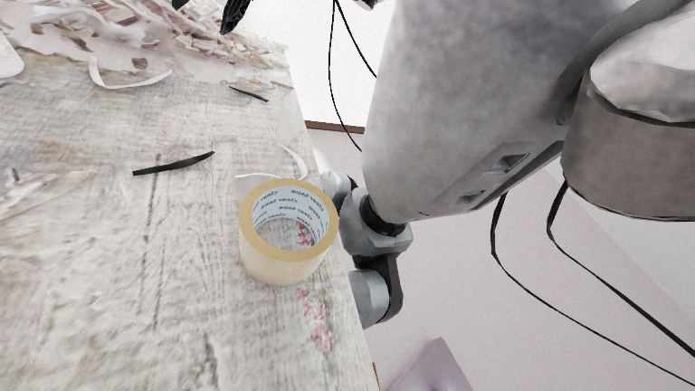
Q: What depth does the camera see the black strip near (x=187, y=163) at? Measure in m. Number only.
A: 0.342
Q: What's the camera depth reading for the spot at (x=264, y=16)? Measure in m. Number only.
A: 1.140
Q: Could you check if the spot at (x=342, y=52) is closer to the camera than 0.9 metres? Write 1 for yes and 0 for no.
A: 0
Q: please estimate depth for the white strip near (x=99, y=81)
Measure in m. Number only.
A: 0.380
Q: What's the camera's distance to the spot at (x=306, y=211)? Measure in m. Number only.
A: 0.328
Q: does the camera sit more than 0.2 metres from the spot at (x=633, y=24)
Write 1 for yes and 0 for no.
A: 0
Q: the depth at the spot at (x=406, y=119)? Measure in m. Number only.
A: 0.219
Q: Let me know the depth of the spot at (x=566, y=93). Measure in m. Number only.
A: 0.133
